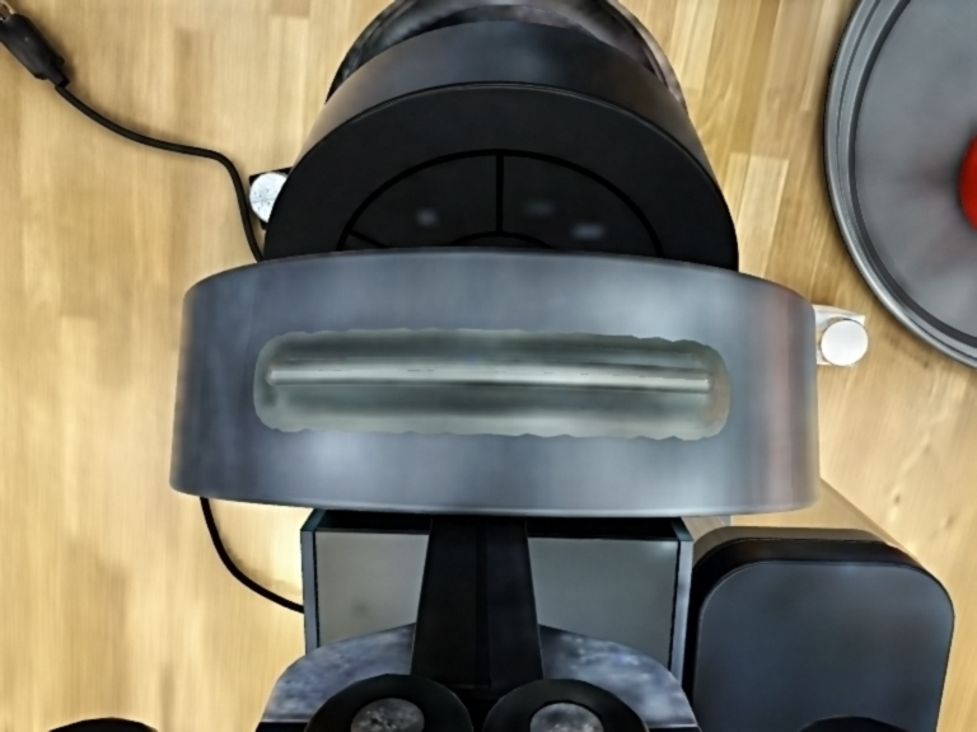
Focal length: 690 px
Prompt: Check which is nearer my gripper tips — point (756, 730) or point (673, 554).
Response: point (673, 554)

Prompt: does point (785, 339) fall within 2 centimetres of gripper tips
Return a boolean.
Response: false

